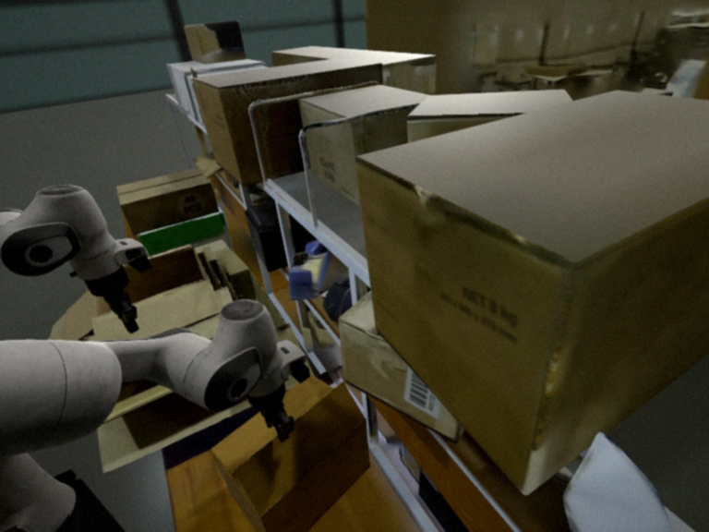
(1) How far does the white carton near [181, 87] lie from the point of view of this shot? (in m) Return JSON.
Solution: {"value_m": 2.108}
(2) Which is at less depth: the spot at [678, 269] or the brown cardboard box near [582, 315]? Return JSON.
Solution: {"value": "brown cardboard box near [582, 315]"}
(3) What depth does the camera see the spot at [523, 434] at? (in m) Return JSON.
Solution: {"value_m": 0.354}
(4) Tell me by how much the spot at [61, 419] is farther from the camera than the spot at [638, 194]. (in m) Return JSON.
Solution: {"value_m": 0.060}
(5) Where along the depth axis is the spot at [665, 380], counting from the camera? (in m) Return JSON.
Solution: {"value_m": 0.466}
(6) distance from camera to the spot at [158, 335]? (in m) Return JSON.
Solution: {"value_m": 0.643}
